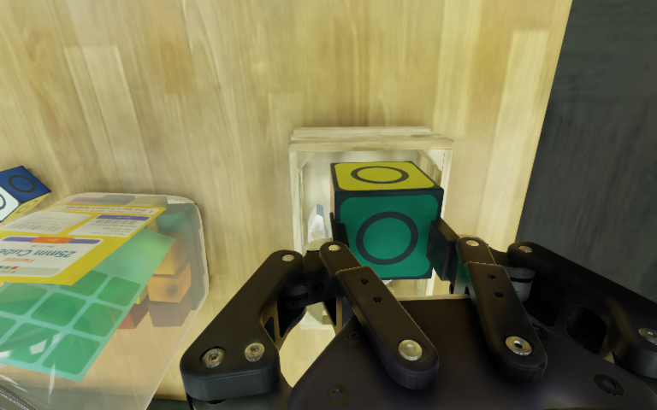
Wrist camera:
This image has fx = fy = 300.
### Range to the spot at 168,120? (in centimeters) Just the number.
24.6

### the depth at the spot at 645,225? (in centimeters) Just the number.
111.4

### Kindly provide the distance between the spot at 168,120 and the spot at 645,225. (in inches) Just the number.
61.9

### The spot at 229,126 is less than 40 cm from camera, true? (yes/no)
Yes

